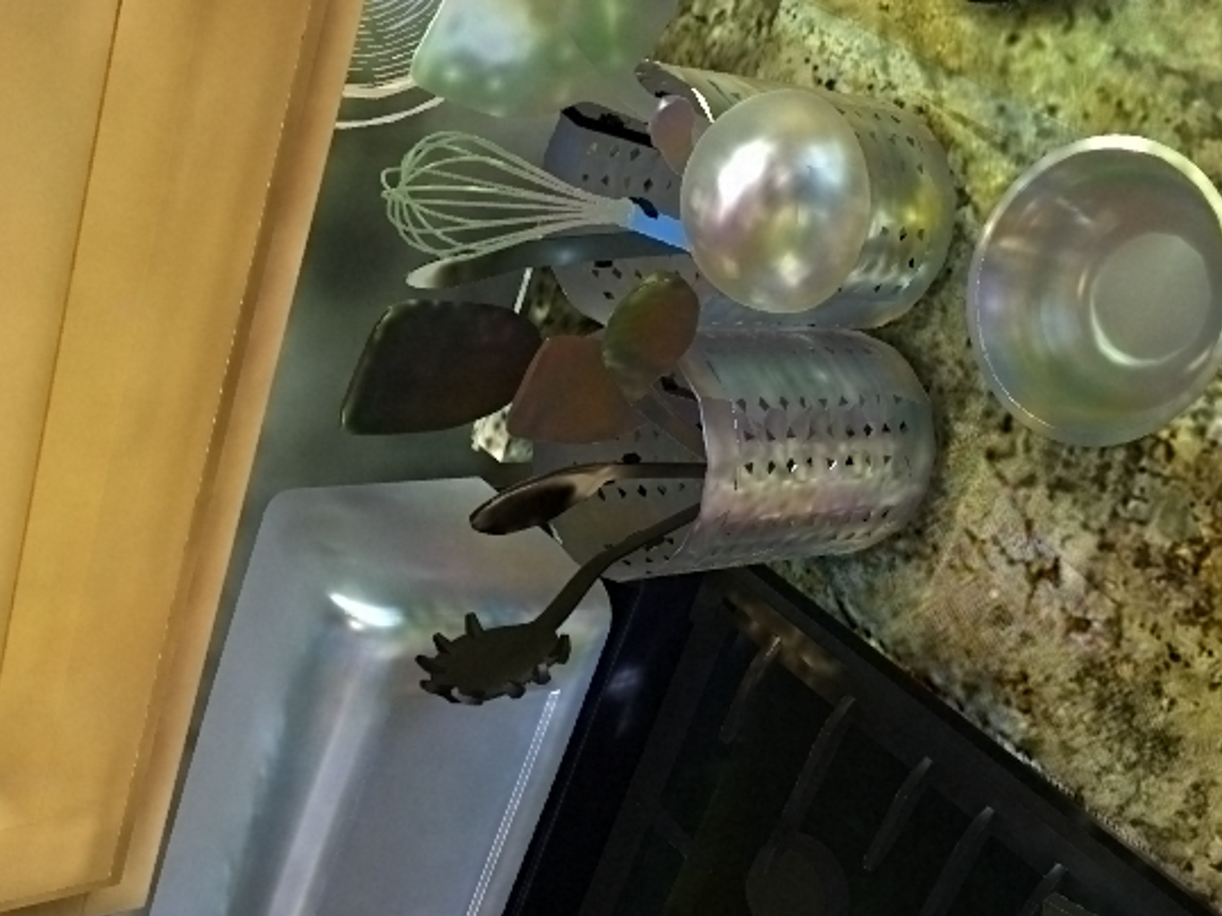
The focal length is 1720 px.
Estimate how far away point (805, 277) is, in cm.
68.3
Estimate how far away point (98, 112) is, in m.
0.405
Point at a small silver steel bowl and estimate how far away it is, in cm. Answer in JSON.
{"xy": [1096, 232], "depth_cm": 81.6}
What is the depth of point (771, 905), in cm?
101.5
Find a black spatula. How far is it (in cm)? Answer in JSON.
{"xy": [461, 352], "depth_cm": 77.7}
